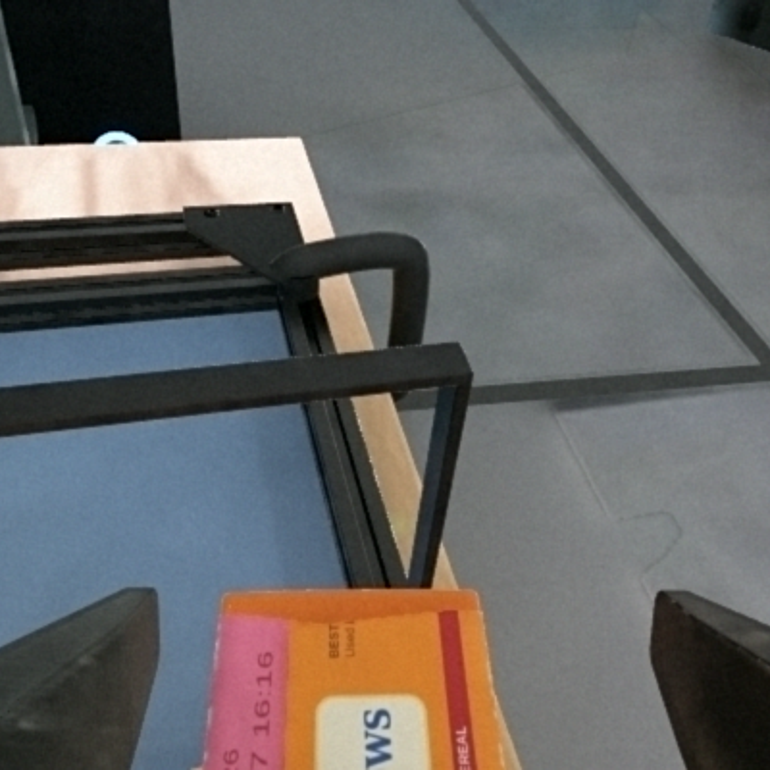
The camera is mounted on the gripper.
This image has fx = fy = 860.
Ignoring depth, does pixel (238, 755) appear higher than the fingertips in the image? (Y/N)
N
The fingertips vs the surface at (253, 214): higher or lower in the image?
lower
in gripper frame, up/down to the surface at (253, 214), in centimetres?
4.0 cm up
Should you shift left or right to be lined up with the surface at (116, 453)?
left
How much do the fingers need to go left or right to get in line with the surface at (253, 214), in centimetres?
7.0 cm to the left
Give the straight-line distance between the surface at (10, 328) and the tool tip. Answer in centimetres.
around 37.8 cm
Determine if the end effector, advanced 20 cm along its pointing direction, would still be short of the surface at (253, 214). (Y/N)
Y
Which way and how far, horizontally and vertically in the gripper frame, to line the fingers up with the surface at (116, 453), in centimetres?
11.6 cm to the left, 5.8 cm down
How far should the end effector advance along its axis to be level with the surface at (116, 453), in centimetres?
around 26.8 cm
